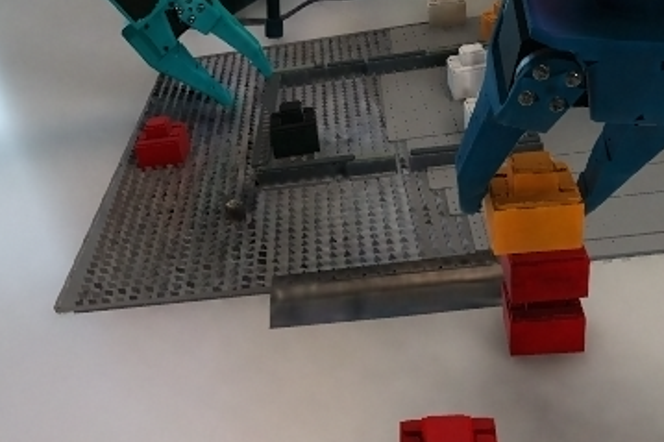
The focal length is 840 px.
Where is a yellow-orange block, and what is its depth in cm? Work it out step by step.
Position in the image: (546, 215)
Edges: (530, 151), (537, 251)
Size in the image = √((537 - 530)² + (251 - 151)²) = 100 px
Actual size ≈ 3.8 cm
Depth = focal length × actual size / size in the image = 840 × 3.8 / 100 = 31.9 cm
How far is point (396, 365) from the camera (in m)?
0.392
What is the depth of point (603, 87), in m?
0.252
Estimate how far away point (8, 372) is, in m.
0.443
